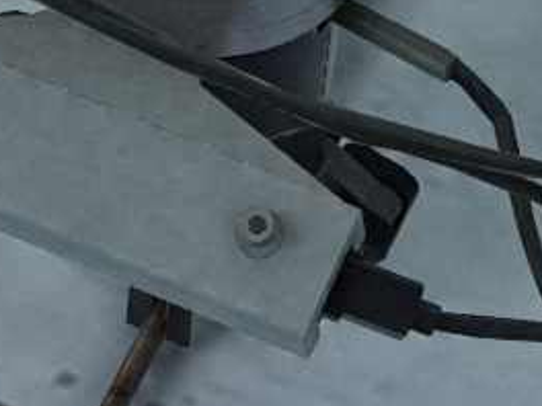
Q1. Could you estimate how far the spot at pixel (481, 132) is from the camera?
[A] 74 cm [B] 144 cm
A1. [B] 144 cm

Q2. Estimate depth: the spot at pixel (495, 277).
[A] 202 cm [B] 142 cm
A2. [B] 142 cm

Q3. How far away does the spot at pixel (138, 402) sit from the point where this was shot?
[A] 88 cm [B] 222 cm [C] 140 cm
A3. [C] 140 cm

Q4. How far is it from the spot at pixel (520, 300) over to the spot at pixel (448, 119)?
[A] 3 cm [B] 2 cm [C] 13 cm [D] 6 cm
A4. [D] 6 cm

